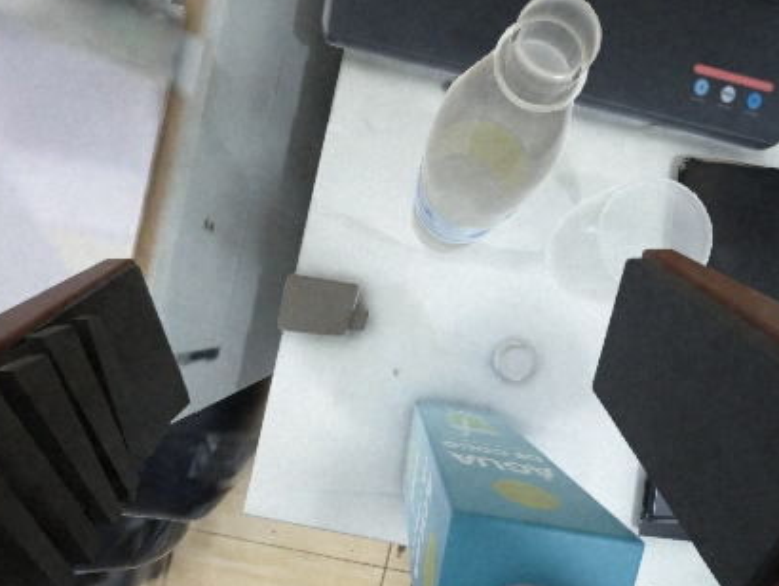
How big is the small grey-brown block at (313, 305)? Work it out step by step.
Physical span ≈ 7.3 cm
Edge pixels: (281, 301), (370, 313)
Apparent span = sqrt((370 - 281)^2 + (313 - 301)^2) = 90 px
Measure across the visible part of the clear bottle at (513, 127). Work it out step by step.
Physical span ≈ 5.5 cm
Edge pixels: (446, 94), (562, 152)
Apparent span = sqrt((562 - 446)^2 + (152 - 94)^2) = 130 px
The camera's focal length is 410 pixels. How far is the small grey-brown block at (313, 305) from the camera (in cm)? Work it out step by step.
Depth = focal length * physical span / apparent span = 410 * 7.3 / 90 = 33.3 cm
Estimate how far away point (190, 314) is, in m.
0.332
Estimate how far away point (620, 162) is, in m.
0.359
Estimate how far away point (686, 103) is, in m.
0.330
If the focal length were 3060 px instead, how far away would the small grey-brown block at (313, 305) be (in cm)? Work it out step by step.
Depth = focal length * physical span / apparent span = 3060 * 7.3 / 90 = 248.2 cm
